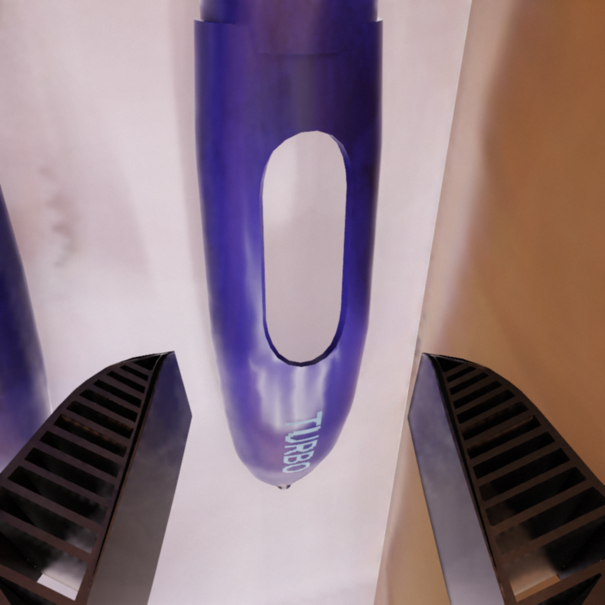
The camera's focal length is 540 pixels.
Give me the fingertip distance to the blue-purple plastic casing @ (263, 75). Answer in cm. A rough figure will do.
around 6 cm

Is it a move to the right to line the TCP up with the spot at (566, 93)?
yep

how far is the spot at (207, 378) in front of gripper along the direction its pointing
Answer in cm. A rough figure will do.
around 2 cm

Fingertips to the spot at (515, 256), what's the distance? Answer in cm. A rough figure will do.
around 5 cm

